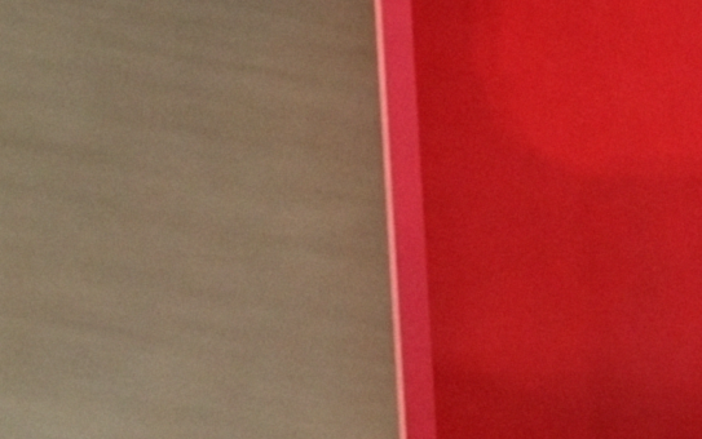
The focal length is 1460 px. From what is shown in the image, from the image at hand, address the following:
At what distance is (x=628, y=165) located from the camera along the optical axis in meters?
0.211

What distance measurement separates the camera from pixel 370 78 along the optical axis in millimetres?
213

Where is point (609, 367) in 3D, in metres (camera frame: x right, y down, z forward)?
(0.037, 0.021, 0.211)

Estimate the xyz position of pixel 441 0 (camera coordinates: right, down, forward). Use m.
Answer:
(0.013, -0.032, 0.210)

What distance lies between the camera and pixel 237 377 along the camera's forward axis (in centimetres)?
21.4

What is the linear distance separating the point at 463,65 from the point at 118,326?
0.063 m

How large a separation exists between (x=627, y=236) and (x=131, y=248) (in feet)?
0.236

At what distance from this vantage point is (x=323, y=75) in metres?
0.213

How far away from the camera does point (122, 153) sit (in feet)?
0.701

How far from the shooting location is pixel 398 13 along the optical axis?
0.317ft

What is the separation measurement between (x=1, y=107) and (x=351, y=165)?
52mm

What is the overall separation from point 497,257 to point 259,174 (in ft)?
0.120

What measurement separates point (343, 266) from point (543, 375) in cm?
3.3

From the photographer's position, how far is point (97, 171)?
0.701 feet

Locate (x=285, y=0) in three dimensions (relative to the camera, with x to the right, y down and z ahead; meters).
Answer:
(-0.010, -0.032, 0.213)

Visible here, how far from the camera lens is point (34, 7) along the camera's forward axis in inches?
8.40

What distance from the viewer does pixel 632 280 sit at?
0.692ft

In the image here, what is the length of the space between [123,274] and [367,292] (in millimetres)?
36
